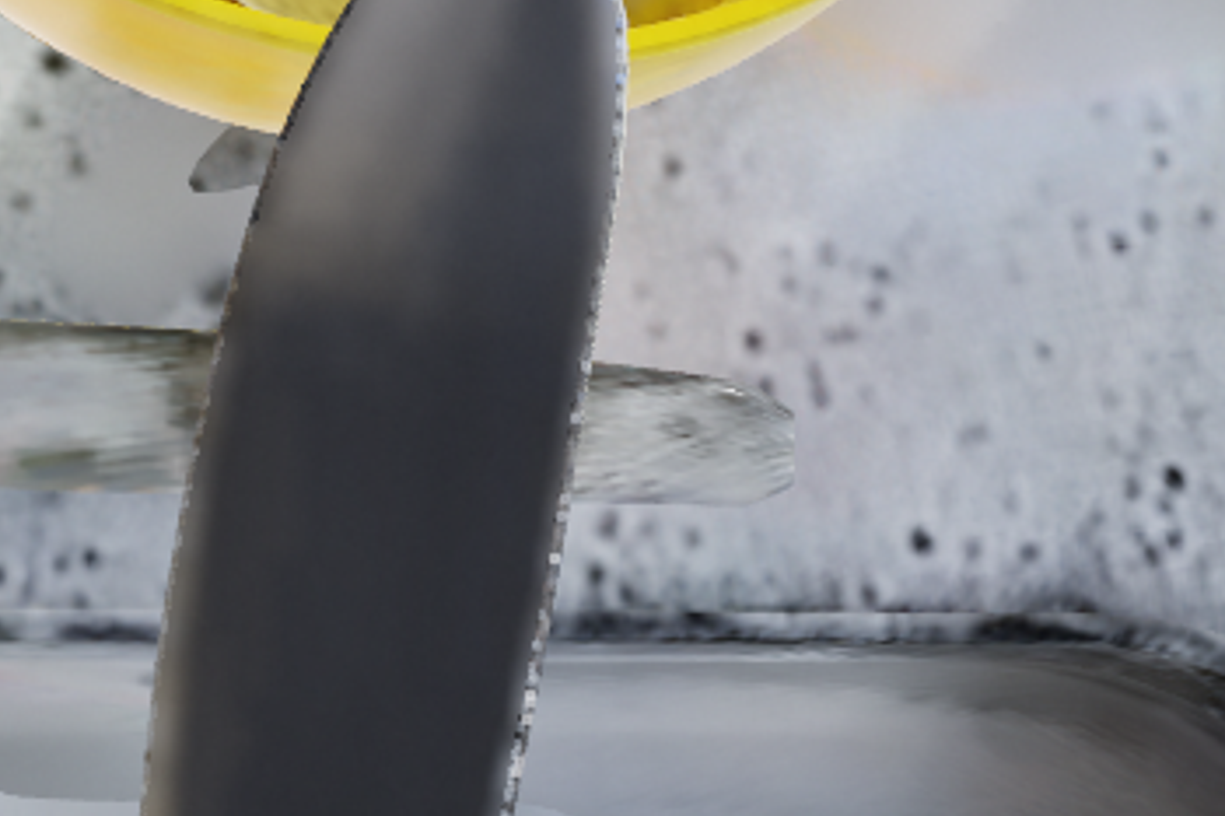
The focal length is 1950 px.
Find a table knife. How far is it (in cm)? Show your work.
Location: (355, 600)
Opposite edges: (182, 503), (559, 566)
Size in the image = √((559 − 182)² + (566 − 503)²) = 382 px
Real size ≈ 1.7 cm
Distance = focal length × real size ÷ size in the image = 1950 × 1.7 ÷ 382 = 8.7 cm
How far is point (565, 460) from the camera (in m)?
0.083
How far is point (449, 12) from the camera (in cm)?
7.6
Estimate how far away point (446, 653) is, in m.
0.087
